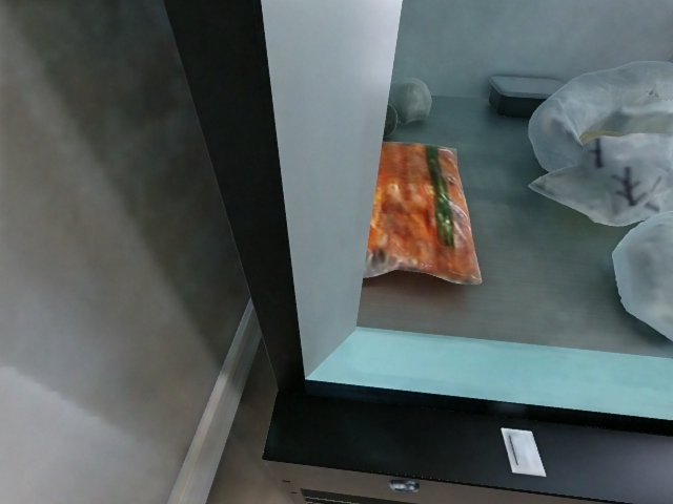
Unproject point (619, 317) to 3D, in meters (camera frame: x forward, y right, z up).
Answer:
(0.272, 0.261, -0.060)

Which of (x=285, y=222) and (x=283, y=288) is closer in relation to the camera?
(x=285, y=222)

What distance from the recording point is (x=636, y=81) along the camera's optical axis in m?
0.424

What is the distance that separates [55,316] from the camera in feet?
0.830

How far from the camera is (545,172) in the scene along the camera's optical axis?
0.458 meters

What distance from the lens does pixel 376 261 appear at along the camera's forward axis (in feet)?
0.885

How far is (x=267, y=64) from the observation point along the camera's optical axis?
8.1cm

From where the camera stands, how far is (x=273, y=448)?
0.742 ft

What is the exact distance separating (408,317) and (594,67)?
2.510 feet

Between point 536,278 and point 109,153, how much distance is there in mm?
445

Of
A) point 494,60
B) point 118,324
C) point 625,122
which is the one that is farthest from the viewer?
point 494,60

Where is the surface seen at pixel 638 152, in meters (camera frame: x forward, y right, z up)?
(0.314, 0.321, 0.105)

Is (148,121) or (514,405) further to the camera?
(148,121)

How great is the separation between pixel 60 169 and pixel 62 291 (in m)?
0.104

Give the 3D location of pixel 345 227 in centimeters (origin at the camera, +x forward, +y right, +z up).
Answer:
(14.9, 0.5, 1.2)

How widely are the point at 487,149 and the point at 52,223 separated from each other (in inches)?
22.86

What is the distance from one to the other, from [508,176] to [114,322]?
21.57 inches

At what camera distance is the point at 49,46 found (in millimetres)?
227

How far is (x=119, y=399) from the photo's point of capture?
337 mm

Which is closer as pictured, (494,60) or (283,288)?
(283,288)

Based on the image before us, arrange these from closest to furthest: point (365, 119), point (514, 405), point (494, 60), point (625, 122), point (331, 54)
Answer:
point (331, 54) → point (365, 119) → point (514, 405) → point (625, 122) → point (494, 60)

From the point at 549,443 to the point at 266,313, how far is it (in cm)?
24.7

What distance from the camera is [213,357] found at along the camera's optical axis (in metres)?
0.568
